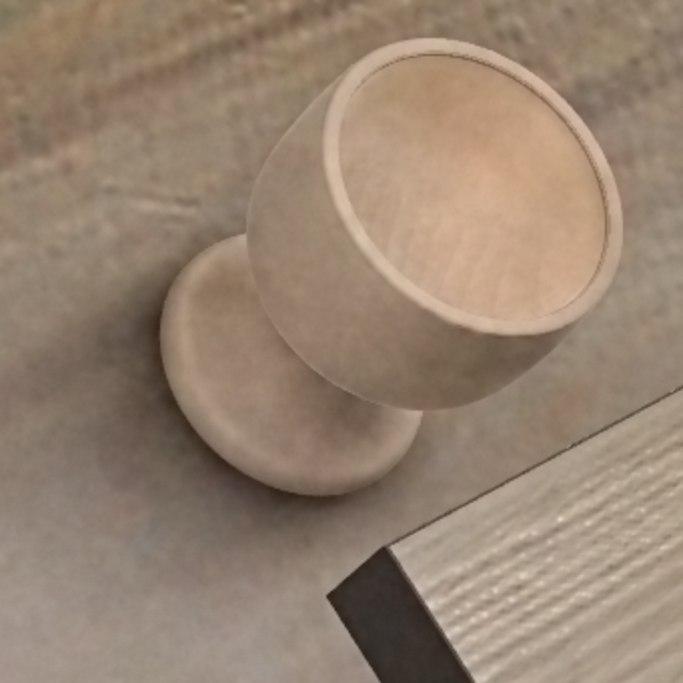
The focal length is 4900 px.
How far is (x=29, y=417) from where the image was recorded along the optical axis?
0.695 metres

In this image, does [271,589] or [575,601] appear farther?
[271,589]

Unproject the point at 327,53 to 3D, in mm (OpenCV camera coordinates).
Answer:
(-2, -44, 752)

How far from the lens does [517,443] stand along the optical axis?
73.4 cm

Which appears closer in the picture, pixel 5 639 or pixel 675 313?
pixel 5 639

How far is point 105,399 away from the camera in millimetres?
702

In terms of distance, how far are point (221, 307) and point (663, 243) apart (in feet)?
0.293

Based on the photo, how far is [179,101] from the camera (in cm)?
73.4

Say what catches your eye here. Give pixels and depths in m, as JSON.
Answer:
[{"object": "wooden egg cup", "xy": [503, 203], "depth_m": 0.700}]

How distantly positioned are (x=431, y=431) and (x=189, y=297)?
0.044 metres

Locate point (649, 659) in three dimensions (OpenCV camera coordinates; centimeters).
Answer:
(3.5, 3.6, 55.8)

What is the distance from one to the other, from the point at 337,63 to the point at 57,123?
0.172 feet

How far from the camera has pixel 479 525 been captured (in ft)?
1.822

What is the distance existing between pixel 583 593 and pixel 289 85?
202 millimetres

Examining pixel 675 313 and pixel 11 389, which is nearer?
pixel 11 389

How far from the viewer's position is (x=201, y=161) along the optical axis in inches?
28.75

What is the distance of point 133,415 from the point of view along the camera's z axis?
703 mm

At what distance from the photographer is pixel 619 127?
0.773 m
